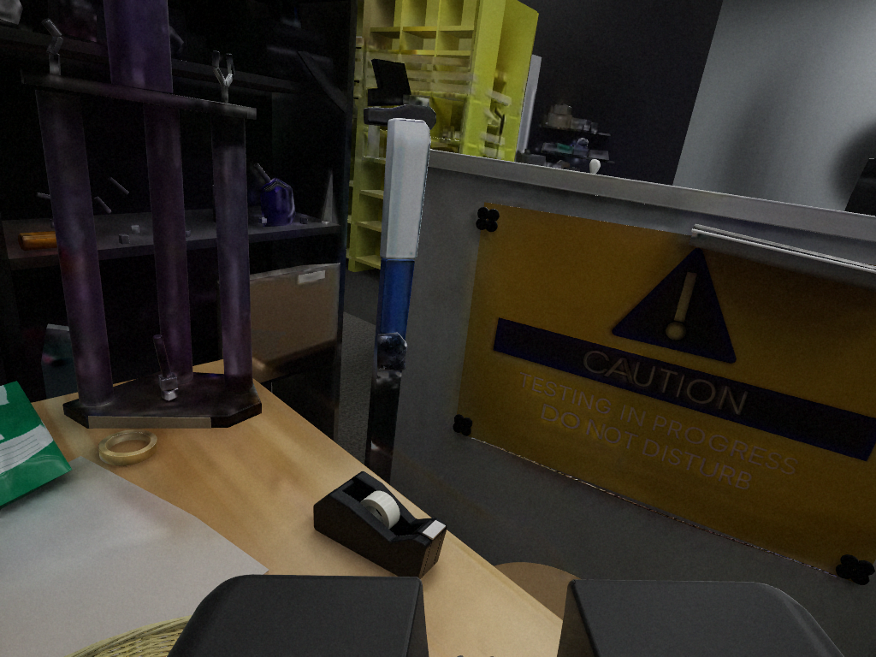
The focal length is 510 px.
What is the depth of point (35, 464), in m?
0.575
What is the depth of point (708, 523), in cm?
111.0
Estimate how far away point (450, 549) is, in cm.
58.0
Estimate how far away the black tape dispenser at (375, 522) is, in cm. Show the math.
Actual span ≈ 13.6 cm
Edge pixels: (328, 493), (437, 562)
Span in the image = √((437 − 328)² + (562 − 493)²) = 129 px
Depth = focal length × actual span / span in the image = 510 × 13.6 / 129 = 53.8 cm
